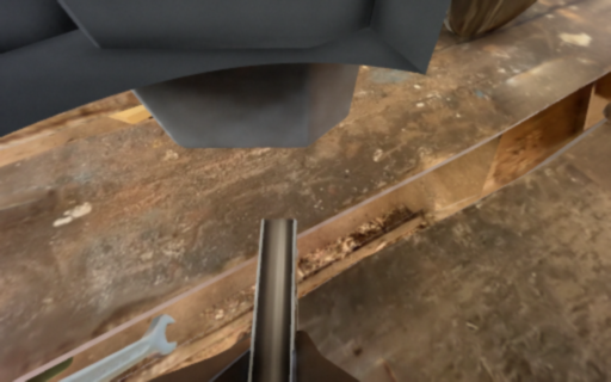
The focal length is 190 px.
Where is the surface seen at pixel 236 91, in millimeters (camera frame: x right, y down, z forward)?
(-8, -11, 20)

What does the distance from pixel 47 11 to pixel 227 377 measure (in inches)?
2.61

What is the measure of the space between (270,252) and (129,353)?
266 mm

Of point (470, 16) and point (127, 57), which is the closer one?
point (127, 57)

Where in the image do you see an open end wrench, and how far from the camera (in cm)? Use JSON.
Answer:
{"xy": [127, 356], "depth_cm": 19.6}

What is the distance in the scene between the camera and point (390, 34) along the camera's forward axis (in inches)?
0.67

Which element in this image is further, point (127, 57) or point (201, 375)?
point (201, 375)

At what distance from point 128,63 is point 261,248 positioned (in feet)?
0.209

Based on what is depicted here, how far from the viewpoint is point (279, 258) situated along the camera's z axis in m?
0.069

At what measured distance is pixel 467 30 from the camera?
0.220 m

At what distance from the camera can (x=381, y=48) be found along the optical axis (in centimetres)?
1.7

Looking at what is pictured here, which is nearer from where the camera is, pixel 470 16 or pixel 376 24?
pixel 376 24

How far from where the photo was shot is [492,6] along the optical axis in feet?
0.673

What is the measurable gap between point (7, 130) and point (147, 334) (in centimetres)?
34.1

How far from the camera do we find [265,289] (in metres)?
0.065

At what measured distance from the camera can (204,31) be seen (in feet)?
0.052

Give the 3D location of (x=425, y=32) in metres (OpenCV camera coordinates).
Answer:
(0.009, -0.011, 0.013)

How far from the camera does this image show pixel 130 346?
203mm
